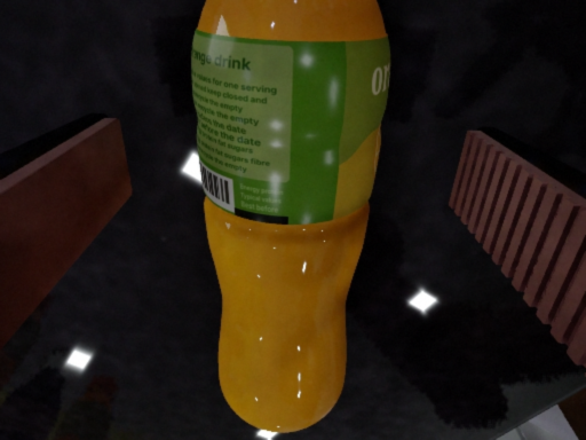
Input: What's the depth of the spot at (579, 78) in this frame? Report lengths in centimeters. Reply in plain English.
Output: The spot at (579, 78) sits 11.7 cm from the camera.
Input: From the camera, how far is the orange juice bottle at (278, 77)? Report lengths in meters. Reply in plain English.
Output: From where the picture was taken, the orange juice bottle at (278, 77) is about 0.073 m away.
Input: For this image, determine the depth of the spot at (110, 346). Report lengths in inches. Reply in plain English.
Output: Seen from the camera, the spot at (110, 346) lies at a depth of 7.1 in.
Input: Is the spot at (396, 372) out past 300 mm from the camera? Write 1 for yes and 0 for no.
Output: 0
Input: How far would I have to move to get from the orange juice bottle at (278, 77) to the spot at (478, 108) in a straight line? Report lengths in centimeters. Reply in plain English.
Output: As the crow flies, the orange juice bottle at (278, 77) to the spot at (478, 108) is 7.8 cm.
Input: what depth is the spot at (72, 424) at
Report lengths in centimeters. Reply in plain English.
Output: The distance between the lens and the spot at (72, 424) is 21.2 cm.
